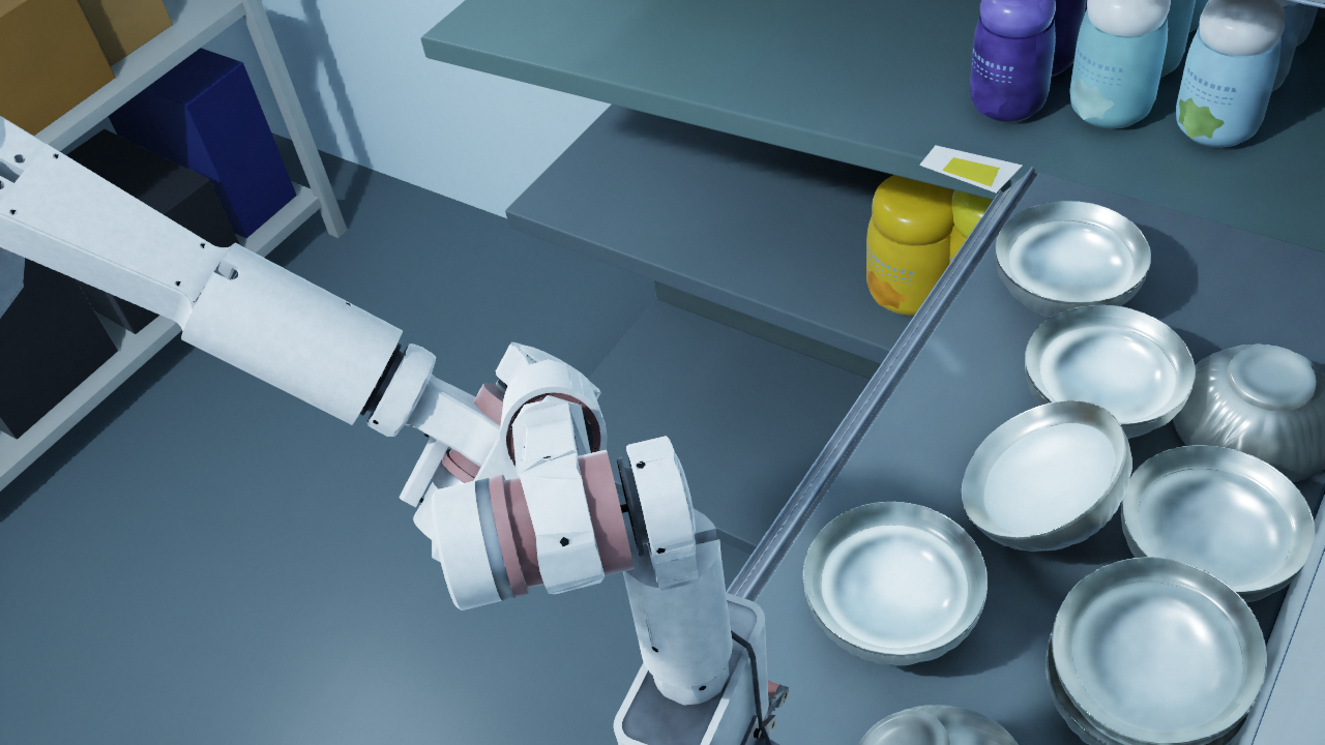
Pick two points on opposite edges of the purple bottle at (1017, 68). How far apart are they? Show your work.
Physical size ≈ 7.9 cm
Edges: (971, 65), (1051, 71)
Apparent size = sqrt((1051 - 971)^2 + (71 - 65)^2) = 80 px
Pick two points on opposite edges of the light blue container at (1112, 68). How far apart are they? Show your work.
Physical size ≈ 8.3 cm
Edges: (1073, 63), (1160, 75)
Apparent size = sqrt((1160 - 1073)^2 + (75 - 63)^2) = 88 px
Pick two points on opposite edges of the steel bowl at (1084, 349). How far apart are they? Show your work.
Physical size ≈ 11.7 cm
Edges: (1031, 336), (1189, 395)
Apparent size = sqrt((1189 - 1031)^2 + (395 - 336)^2) = 169 px
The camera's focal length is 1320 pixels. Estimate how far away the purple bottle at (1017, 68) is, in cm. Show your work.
Distance = focal length * physical size / apparent size = 1320 * 7.9 / 80 = 130.3 cm
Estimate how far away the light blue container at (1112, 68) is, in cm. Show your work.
Distance = focal length * physical size / apparent size = 1320 * 8.3 / 88 = 124.5 cm
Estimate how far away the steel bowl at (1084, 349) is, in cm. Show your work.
Distance = focal length * physical size / apparent size = 1320 * 11.7 / 169 = 91.4 cm
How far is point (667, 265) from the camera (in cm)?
184.4
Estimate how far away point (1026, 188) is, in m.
1.162
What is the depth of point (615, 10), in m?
1.585
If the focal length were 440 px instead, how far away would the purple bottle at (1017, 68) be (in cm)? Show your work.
Distance = focal length * physical size / apparent size = 440 * 7.9 / 80 = 43.5 cm
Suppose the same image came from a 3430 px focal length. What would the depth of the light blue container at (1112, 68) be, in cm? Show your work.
Distance = focal length * physical size / apparent size = 3430 * 8.3 / 88 = 323.5 cm
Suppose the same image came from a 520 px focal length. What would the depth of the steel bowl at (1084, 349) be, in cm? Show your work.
Distance = focal length * physical size / apparent size = 520 * 11.7 / 169 = 36.0 cm
